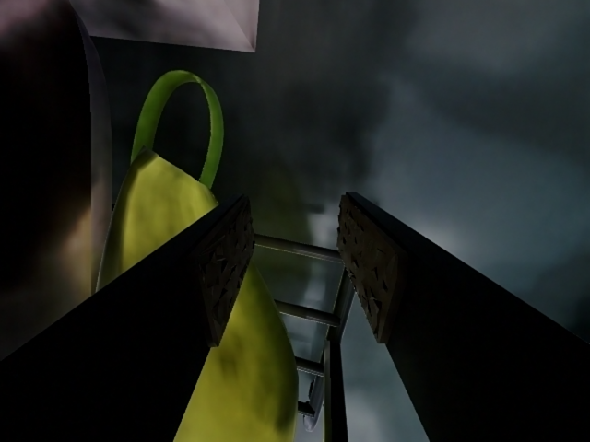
Query: Report the depth value at the point at [185, 211].
A. 39.1cm
B. 12.6cm
C. 7.1cm
D. 22.2cm
Result: B. 12.6cm
Query: From the point at [14, 255], how far is the point at [528, 257]?
A. 65.7cm
B. 111.7cm
Result: A. 65.7cm
Query: What's the range from the camera to the point at [525, 192]?
A. 8.9cm
B. 16.2cm
C. 29.6cm
Result: C. 29.6cm
Query: Please report the distance between the lens and the point at [14, 255].
A. 7.6cm
B. 16.4cm
C. 35.4cm
D. 76.6cm
Result: B. 16.4cm
Query: I'd like the distance from the camera to the point at [332, 186].
A. 19.5cm
B. 33.8cm
Result: B. 33.8cm
Query: depth from camera for the point at [262, 37]
A. 4.8cm
B. 8.8cm
C. 16.1cm
D. 29.4cm
Result: D. 29.4cm
Query: What depth does the camera see the point at [152, 175] at?
A. 7.2cm
B. 21.7cm
C. 37.7cm
D. 12.5cm
Result: D. 12.5cm
Query: Quick one: depth of the point at [528, 257]?
A. 66.6cm
B. 31.9cm
Result: B. 31.9cm
